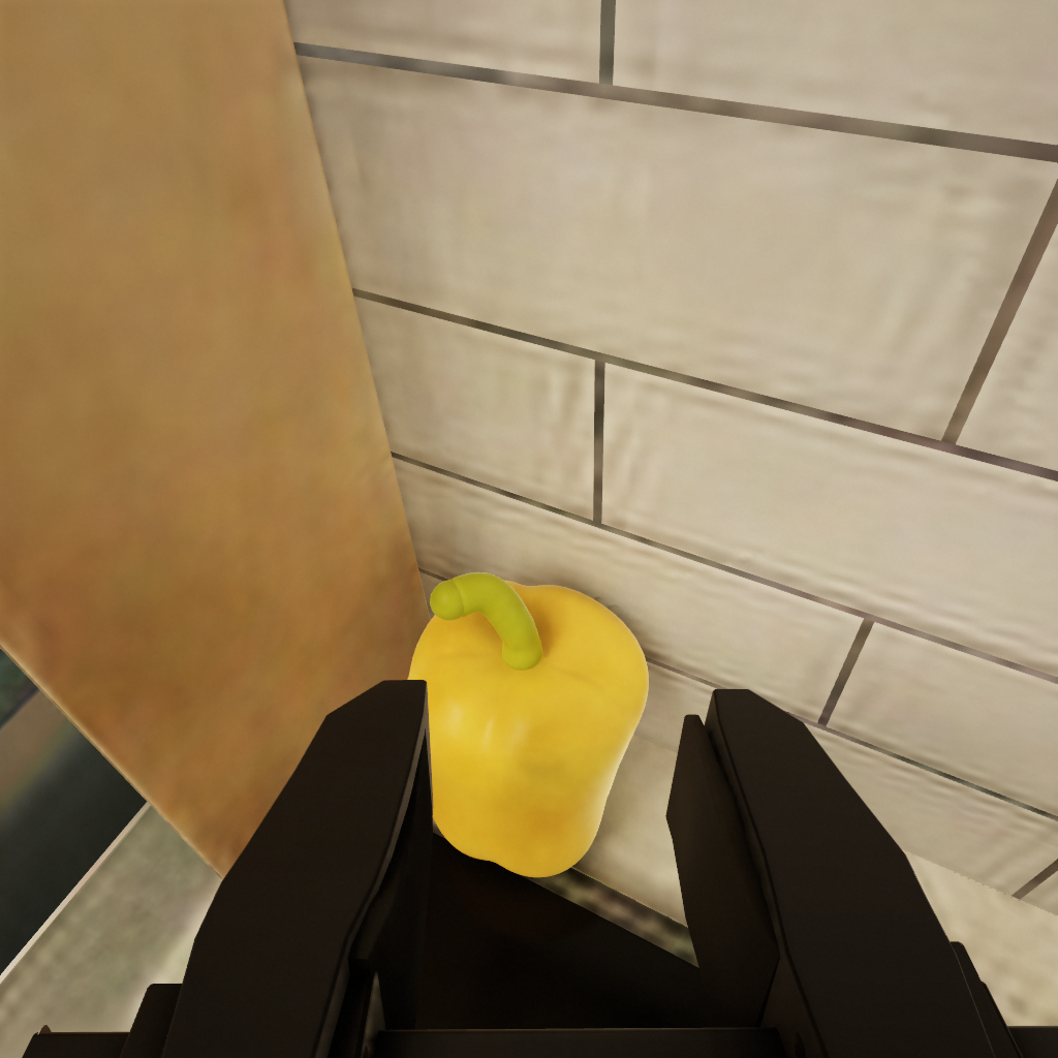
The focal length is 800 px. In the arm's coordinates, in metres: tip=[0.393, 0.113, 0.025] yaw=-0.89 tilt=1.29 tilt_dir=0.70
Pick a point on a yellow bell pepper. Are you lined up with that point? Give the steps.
Yellow bell pepper: pixel (554, 659)
Where the gripper would land, going straight down: (564, 931)
Gap right in the image ≈ 0.000 m
Gap up in the image ≈ 0.033 m
Image right, in the arm's axes = (cos(yaw), sin(yaw)) = (cos(-0.89), sin(-0.89)) = (0.629, -0.777)
Image up, in the arm's axes = (-sin(yaw), cos(yaw)) = (0.777, 0.629)
Move = gap right × image right + gap up × image up = 0.000 × (0.629, -0.777) + 0.033 × (0.777, 0.629) = (0.026, 0.021) m
New position = tip + move = (0.393, 0.113) + (0.026, 0.021) = (0.419, 0.134) m
Distance to move = √(0.026² + 0.021²) = 0.033 m
Lined up (within 0.02 m)? 0.033 ≥ 0.02, so no
